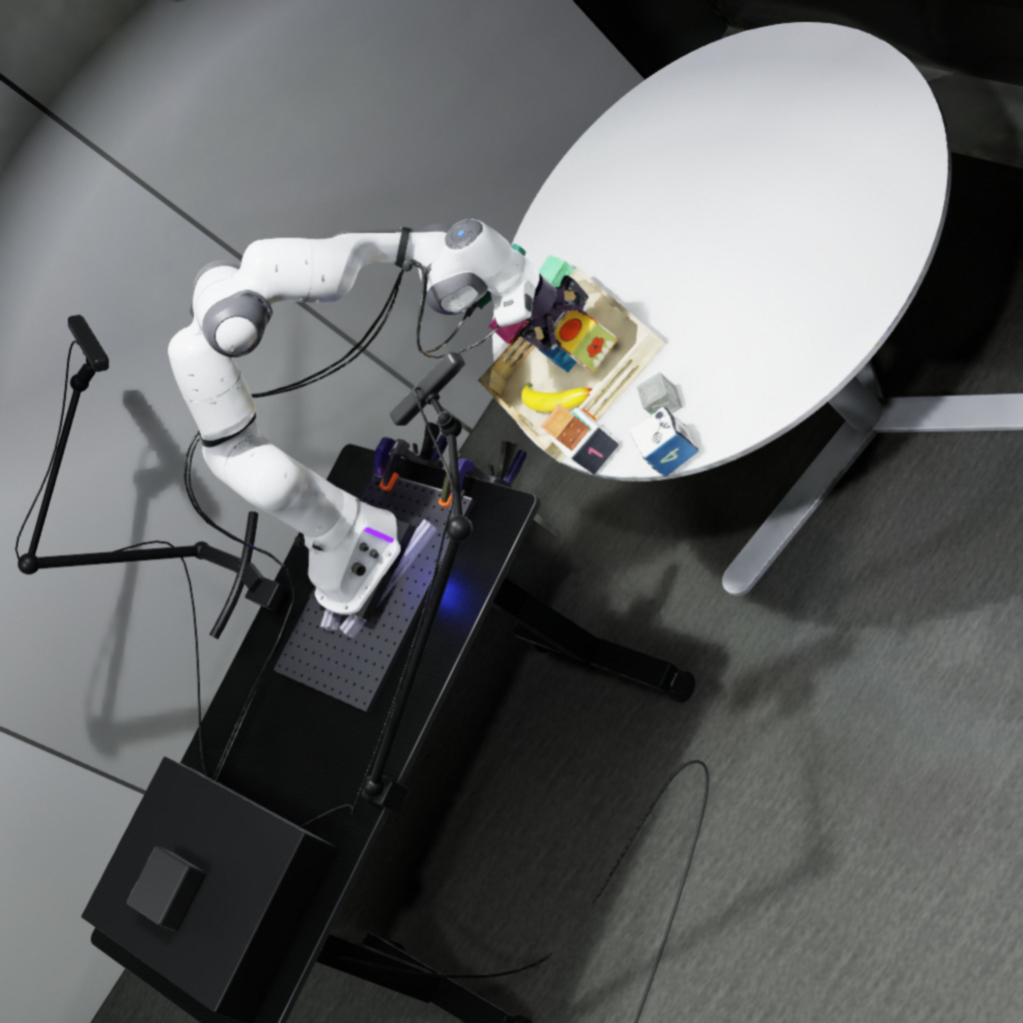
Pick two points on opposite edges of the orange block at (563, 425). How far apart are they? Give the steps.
Actual span ≈ 7.5 cm
Edges: (549, 414), (581, 440)
Span in pixels = √((581 - 549)² + (440 - 414)²) = 41 px
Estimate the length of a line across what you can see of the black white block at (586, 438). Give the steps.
Actual span ≈ 8.3 cm
Edges: (569, 459), (599, 424)
Span in pixels = √((599 - 569)² + (459 - 424)²) = 46 px
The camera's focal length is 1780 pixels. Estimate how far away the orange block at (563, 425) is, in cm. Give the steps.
Depth = focal length × actual span / span in pixels = 1780 × 7.5 / 41 = 325.6 cm
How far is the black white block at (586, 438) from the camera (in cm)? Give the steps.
Depth = focal length × actual span / span in pixels = 1780 × 8.3 / 46 = 321.2 cm
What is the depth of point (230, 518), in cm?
431.4
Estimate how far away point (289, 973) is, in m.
3.205
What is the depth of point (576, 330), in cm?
329.5
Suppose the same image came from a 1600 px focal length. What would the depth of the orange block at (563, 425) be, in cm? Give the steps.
Depth = focal length × actual span / span in pixels = 1600 × 7.5 / 41 = 292.7 cm
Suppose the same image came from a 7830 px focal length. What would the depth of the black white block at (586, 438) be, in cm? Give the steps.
Depth = focal length × actual span / span in pixels = 7830 × 8.3 / 46 = 1412.8 cm
